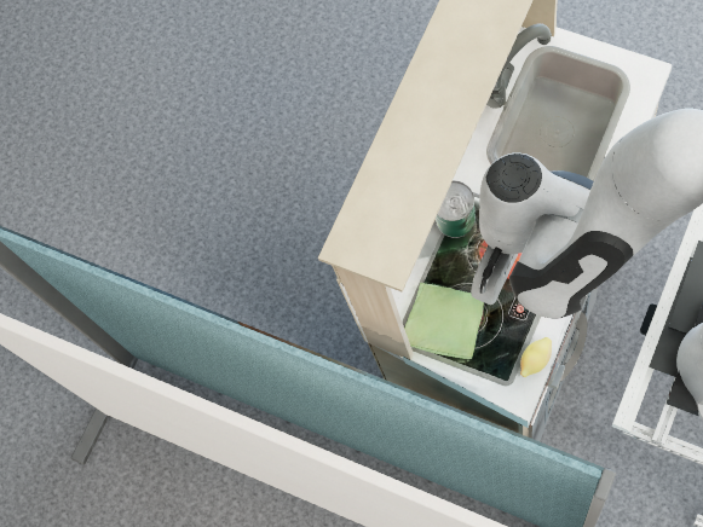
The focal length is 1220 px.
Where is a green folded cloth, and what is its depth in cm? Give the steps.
Position in the image: (436, 320)
Edge pixels: (410, 312), (477, 329)
Apparent span = √((477 − 410)² + (329 − 312)²) = 69 px
Real span ≈ 10.9 cm
Depth = focal length × real span ÷ apparent span = 1220 × 10.9 ÷ 69 = 192.7 cm
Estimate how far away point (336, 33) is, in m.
2.833
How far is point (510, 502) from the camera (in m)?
2.262
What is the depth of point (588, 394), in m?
2.491
